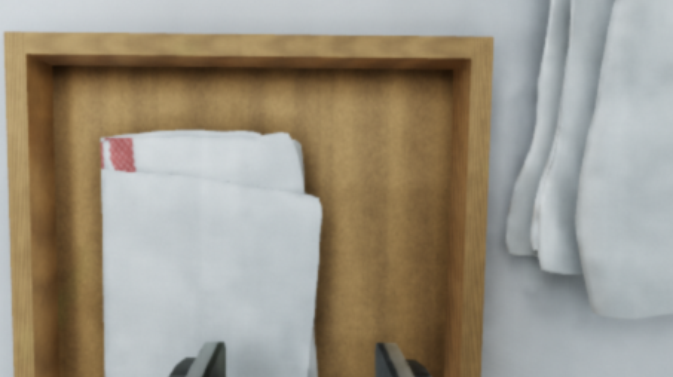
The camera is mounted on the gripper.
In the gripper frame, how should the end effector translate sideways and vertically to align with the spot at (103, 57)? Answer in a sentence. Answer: To center the spot at (103, 57) on the tool axis, the gripper moves 0.07 metres left and 0.11 metres up.
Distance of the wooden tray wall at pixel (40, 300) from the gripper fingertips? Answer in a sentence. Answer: The wooden tray wall at pixel (40, 300) is located 0.11 metres from the end effector's fingertips.
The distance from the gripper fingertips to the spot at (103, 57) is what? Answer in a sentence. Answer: The separation between the fingertips and the spot at (103, 57) measures 0.13 metres.
